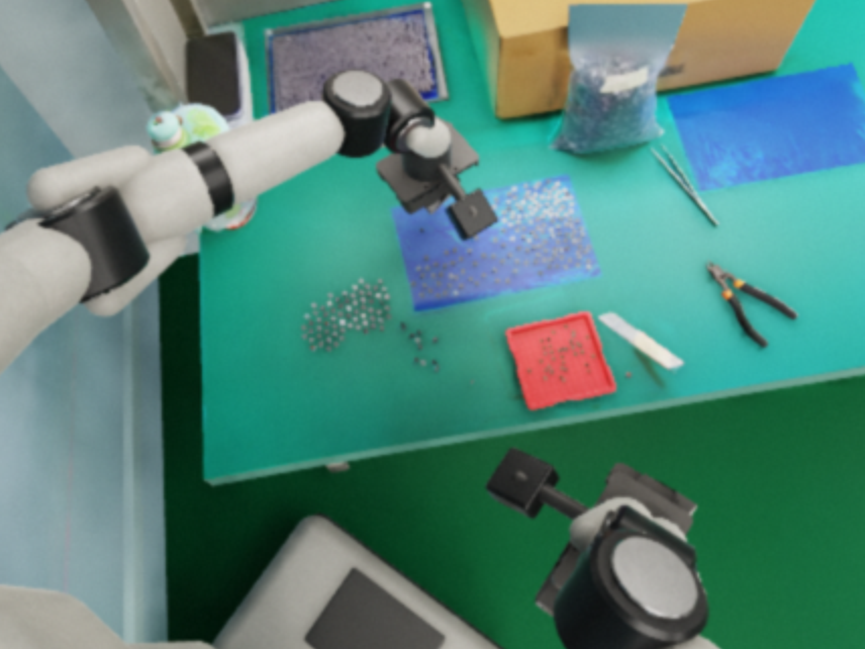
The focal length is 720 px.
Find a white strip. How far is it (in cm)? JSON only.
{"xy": [637, 342], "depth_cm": 81.7}
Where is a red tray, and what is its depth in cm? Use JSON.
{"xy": [548, 391], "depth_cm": 80.8}
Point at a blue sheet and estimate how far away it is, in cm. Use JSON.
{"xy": [793, 116], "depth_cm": 90.8}
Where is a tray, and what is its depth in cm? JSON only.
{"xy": [431, 39], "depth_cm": 103.5}
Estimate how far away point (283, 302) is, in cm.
90.1
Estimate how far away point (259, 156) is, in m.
0.607
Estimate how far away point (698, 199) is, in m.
0.873
